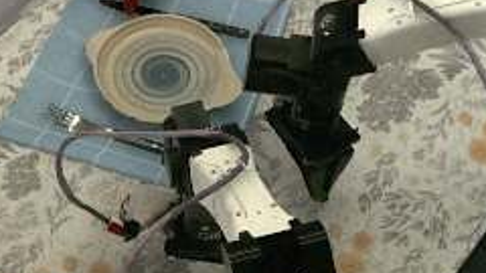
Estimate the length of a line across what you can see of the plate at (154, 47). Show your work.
Physical size ~ 18.8 cm
Opposite edges: (97, 89), (224, 46)
Size in pixels = sqrt((224 - 97)**2 + (89 - 46)**2) = 134 px
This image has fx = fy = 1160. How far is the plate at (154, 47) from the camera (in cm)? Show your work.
Depth = focal length * physical size / size in pixels = 1160 * 18.8 / 134 = 162.7 cm
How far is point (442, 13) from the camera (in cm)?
120.3
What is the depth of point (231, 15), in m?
1.68
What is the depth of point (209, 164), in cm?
114.4
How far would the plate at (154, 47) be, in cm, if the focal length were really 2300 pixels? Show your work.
Depth = focal length * physical size / size in pixels = 2300 * 18.8 / 134 = 322.7 cm
